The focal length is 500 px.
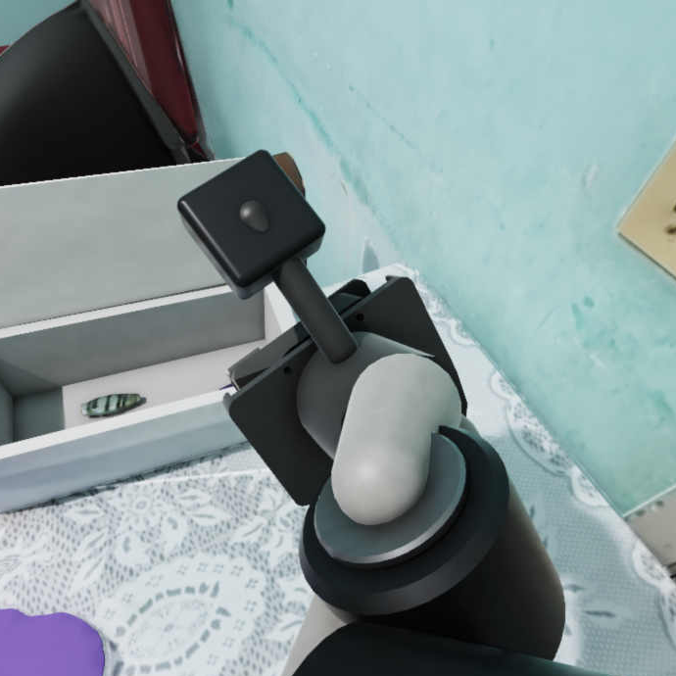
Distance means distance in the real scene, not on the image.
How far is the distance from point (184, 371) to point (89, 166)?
77.0 centimetres

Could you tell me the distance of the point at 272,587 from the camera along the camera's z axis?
414 millimetres

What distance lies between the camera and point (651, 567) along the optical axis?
457mm

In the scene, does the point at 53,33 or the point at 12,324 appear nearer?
the point at 12,324

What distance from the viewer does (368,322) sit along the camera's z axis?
226 mm

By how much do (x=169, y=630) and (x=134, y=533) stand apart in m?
0.085

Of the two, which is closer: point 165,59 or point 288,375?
point 288,375

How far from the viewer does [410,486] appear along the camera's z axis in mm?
115

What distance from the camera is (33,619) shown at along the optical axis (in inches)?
14.89

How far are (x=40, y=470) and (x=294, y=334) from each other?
287 mm

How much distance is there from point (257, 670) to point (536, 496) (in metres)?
0.295

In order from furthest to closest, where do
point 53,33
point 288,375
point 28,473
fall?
point 53,33
point 28,473
point 288,375

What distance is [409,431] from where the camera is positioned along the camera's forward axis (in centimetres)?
12.6

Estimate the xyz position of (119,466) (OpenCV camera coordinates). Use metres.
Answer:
(-0.191, 0.113, 0.434)

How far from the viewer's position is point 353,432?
12.8cm

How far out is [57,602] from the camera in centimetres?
39.2

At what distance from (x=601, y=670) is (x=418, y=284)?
429 millimetres

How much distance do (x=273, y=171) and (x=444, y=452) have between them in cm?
12.3

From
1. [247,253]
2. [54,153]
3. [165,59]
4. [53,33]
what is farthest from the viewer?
[53,33]

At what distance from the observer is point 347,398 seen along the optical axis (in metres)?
0.180

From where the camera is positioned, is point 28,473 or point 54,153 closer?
point 28,473

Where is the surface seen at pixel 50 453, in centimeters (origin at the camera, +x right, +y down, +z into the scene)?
(-21.9, 8.8, 37.8)

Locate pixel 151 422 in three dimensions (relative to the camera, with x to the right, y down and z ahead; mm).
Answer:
(-148, 68, 396)
